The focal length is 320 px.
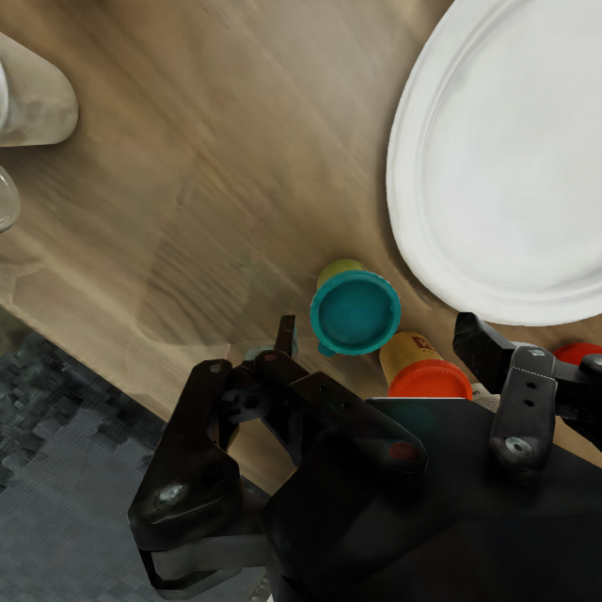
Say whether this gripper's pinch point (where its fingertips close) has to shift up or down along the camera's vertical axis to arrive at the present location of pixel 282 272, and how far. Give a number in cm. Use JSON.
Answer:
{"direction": "up", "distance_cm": 3.1}

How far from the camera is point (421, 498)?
66 mm

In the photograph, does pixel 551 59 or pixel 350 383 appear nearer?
pixel 551 59

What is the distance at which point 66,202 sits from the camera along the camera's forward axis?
21.2cm

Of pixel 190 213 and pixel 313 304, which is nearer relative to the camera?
pixel 313 304

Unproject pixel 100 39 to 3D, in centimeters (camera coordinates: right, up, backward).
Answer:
(-11.3, 14.8, -18.0)

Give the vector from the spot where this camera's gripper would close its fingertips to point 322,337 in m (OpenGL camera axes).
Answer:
(-0.024, -0.011, -0.015)

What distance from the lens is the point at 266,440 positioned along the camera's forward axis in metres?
0.284

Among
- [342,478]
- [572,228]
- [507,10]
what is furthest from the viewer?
[572,228]

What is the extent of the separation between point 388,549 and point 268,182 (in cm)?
19.6

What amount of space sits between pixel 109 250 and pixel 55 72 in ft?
0.336

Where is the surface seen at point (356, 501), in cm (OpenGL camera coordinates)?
(1.1, -4.1, -6.5)

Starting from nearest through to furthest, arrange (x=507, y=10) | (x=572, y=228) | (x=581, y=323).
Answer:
(x=507, y=10)
(x=572, y=228)
(x=581, y=323)

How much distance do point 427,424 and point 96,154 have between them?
0.775 feet

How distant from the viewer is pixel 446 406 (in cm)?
9.3

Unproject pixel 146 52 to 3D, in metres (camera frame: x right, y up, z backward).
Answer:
(-0.088, 0.142, -0.182)

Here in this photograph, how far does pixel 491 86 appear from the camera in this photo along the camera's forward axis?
0.185m

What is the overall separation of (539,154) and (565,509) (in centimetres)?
21.1

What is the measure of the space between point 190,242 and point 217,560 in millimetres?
190

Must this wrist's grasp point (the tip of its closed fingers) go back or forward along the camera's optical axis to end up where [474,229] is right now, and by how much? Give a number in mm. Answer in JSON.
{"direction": "forward", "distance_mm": 45}

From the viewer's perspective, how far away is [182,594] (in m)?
0.068

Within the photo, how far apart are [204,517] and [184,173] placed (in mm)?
196

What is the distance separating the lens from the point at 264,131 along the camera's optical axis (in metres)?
0.196

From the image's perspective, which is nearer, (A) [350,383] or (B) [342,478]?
(B) [342,478]

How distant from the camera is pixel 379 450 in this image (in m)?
0.071

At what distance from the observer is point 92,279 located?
231 millimetres

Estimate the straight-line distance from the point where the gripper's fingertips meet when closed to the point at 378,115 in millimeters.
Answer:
125
